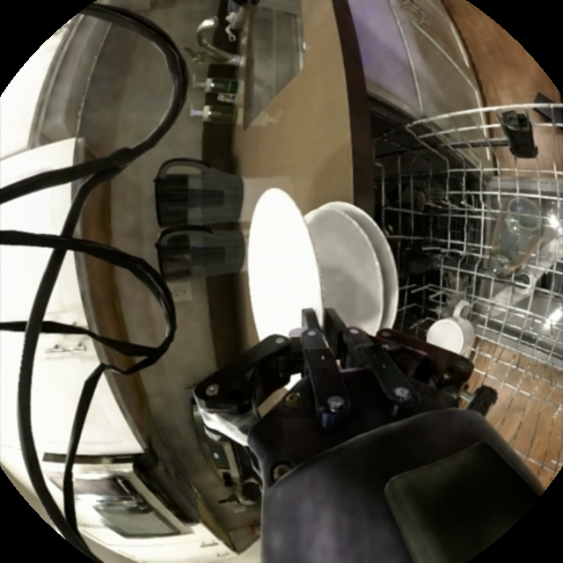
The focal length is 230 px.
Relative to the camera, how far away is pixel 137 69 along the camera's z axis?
19.44 inches

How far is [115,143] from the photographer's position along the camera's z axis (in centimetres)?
56.1

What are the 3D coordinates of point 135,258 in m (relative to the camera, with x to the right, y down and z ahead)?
(-0.054, -0.009, 0.074)

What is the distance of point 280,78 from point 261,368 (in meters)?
0.91

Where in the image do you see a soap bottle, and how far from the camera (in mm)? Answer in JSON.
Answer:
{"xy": [221, 114], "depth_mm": 621}

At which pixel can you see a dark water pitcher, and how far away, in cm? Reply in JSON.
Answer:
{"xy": [221, 206], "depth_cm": 63.8}

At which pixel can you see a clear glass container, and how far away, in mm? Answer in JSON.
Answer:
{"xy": [507, 242], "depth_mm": 210}

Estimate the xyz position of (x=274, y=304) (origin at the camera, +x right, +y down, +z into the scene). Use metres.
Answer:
(-0.007, 0.026, 0.258)

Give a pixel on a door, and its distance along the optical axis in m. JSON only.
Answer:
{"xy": [441, 95], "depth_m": 0.337}

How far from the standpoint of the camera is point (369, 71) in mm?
239

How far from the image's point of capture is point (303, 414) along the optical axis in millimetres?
71

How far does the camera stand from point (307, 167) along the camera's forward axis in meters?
0.34

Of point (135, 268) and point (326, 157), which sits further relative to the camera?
point (326, 157)

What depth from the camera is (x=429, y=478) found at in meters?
0.02

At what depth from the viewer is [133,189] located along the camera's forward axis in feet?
2.09

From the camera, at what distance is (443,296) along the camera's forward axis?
1.999ft

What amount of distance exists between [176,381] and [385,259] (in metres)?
0.95

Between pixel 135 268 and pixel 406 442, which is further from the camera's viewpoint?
pixel 135 268

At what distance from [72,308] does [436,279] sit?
39.79 inches

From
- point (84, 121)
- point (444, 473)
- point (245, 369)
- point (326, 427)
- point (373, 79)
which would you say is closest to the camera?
point (444, 473)

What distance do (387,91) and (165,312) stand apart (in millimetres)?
431

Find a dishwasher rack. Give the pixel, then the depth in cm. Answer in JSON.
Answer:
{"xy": [541, 266], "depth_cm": 23.7}
